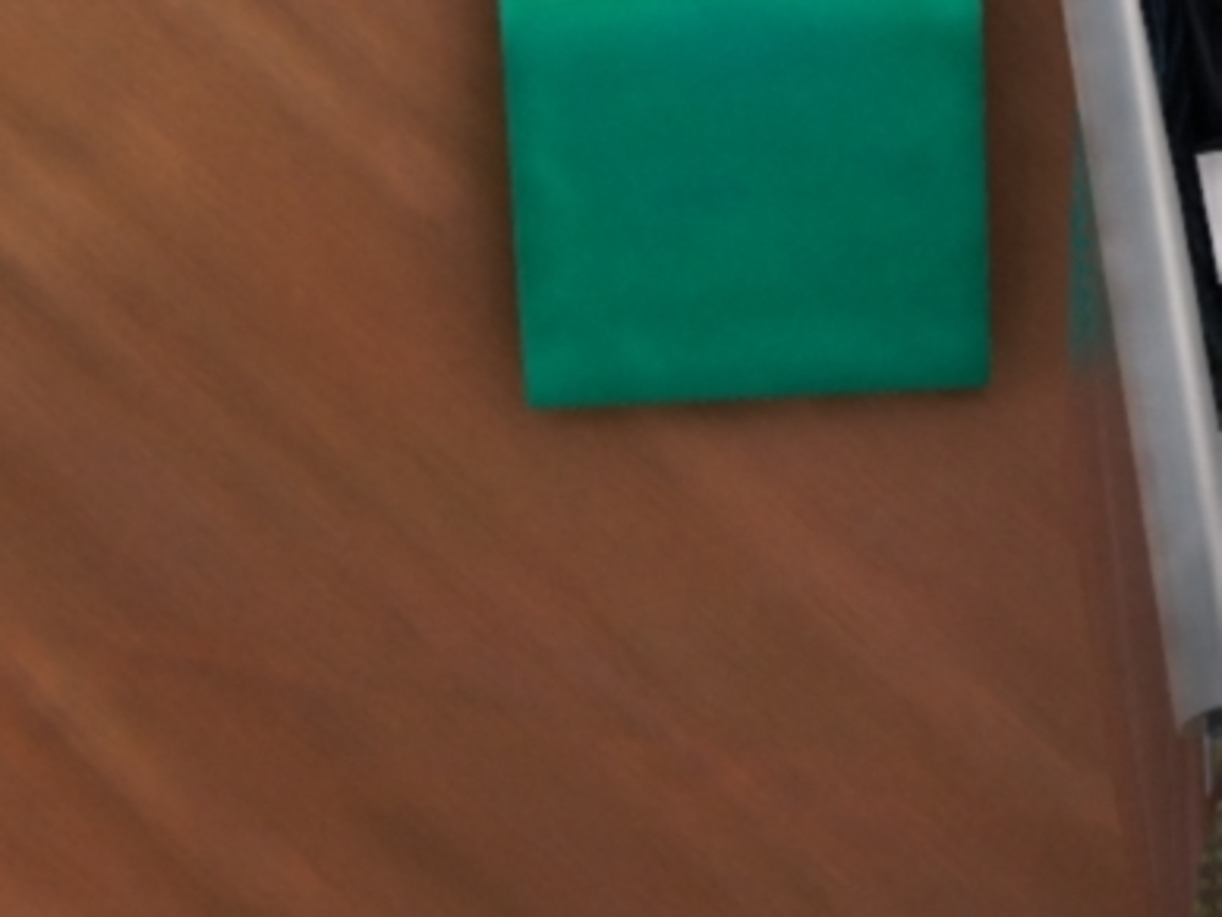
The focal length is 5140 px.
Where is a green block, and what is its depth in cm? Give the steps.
Location: (807, 244)
Edge pixels: (507, 123), (982, 95)
Size in the image = √((982 - 507)² + (123 - 95)²) = 476 px
Actual size ≈ 2.9 cm
Distance = focal length · actual size / size in the image = 5140 · 2.9 / 476 = 31.3 cm
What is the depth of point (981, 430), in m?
0.322
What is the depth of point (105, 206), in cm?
33.5
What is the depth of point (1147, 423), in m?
0.153
